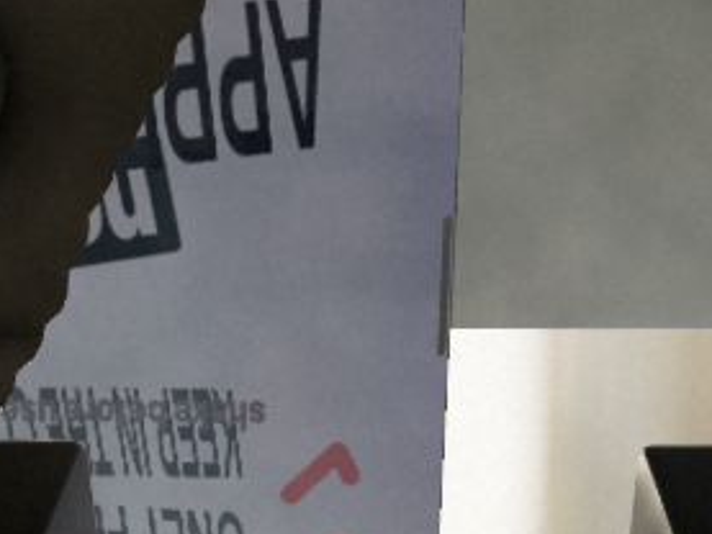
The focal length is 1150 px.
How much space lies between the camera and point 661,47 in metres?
0.264

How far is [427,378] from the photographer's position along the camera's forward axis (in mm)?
143

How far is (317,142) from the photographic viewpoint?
0.135 m

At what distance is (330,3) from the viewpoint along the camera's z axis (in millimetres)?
131

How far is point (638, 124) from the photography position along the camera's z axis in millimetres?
269

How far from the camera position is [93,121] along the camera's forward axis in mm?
270

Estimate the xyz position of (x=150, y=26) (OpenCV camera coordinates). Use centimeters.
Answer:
(-4.7, -5.5, 26.4)

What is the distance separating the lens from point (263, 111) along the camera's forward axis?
134mm

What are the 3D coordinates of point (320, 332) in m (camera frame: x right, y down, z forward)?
(-0.004, 0.008, 0.141)

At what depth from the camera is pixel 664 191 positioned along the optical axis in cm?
27.3

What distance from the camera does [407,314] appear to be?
0.141 m
